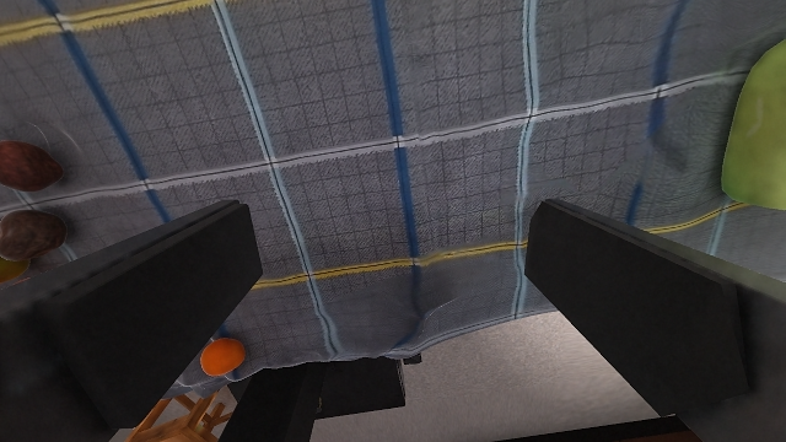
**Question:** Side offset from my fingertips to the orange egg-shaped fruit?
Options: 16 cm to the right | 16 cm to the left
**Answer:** 16 cm to the left

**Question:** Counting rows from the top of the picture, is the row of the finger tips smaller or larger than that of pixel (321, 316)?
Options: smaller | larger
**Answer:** smaller

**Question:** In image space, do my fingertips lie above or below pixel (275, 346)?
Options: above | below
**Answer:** above

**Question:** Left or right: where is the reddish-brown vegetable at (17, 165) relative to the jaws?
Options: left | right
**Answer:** left

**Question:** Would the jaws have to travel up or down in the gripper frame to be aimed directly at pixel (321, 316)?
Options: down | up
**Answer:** down

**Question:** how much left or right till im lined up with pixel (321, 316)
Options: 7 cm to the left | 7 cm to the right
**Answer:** 7 cm to the left

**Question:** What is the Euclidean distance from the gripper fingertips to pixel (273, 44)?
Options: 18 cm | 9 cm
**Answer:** 18 cm

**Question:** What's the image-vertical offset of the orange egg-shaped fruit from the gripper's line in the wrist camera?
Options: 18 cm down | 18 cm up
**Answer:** 18 cm down

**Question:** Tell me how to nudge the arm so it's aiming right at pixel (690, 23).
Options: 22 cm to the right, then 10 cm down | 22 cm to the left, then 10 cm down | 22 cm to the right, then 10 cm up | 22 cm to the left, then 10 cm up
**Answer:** 22 cm to the right, then 10 cm up

